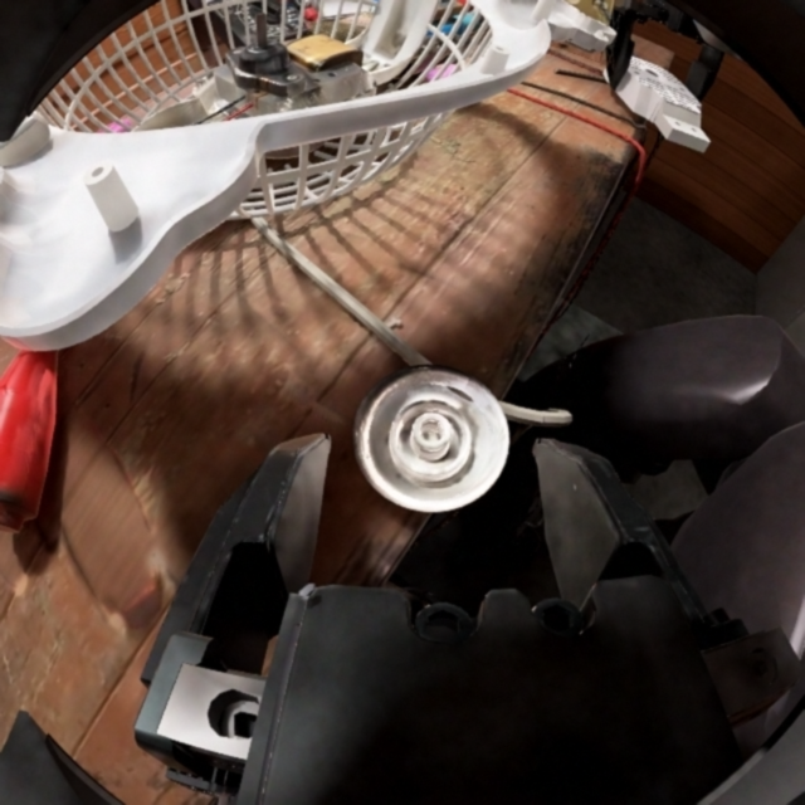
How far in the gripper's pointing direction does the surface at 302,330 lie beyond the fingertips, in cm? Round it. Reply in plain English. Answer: Something like 5cm.
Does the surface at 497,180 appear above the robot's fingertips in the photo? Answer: Yes.
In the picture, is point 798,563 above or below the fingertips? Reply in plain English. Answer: Point 798,563 appears below the fingertips in the picture.
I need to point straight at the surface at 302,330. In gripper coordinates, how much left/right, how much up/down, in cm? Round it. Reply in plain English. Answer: The gripper should go 5cm to the left and 2cm up.
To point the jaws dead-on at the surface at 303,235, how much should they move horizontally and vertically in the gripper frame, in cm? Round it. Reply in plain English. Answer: Aligning the claw with the surface at 303,235 in the gripper's own frame takes 6cm to the left and 5cm up.
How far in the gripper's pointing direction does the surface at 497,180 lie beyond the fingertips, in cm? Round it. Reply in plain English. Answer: Something like 13cm.
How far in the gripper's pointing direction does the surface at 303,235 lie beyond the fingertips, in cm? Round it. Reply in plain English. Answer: Something like 9cm.
